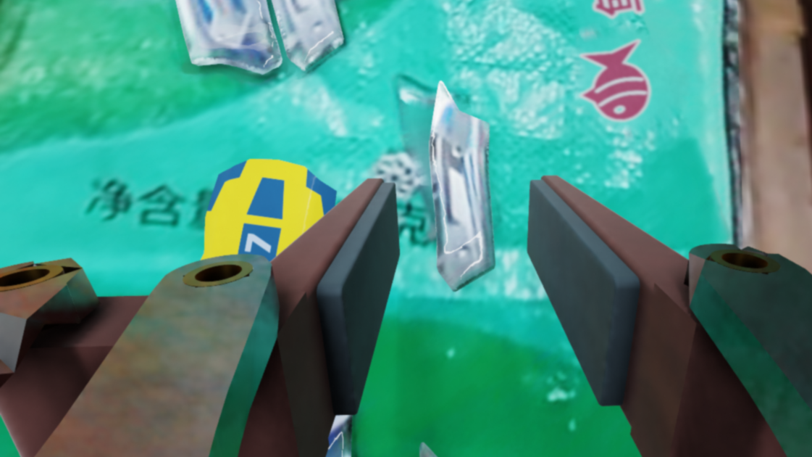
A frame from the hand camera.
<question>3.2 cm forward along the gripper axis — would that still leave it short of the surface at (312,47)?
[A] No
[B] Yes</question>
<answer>B</answer>
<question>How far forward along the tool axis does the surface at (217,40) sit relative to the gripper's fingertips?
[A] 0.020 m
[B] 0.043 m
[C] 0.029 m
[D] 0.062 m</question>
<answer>D</answer>
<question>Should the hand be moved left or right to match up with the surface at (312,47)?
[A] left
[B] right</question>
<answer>A</answer>
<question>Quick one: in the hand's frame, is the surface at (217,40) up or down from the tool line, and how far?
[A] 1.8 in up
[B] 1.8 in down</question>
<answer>A</answer>
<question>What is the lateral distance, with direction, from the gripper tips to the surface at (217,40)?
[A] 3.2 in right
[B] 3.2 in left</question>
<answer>B</answer>
